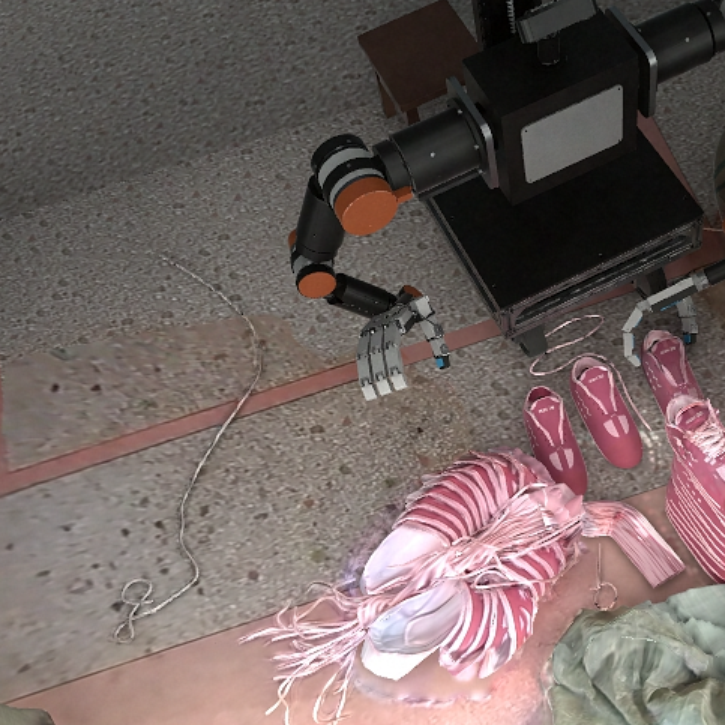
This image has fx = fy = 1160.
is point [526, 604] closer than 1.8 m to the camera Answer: No.
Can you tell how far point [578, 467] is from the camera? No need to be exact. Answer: 2.6 m.
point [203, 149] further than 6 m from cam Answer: No.
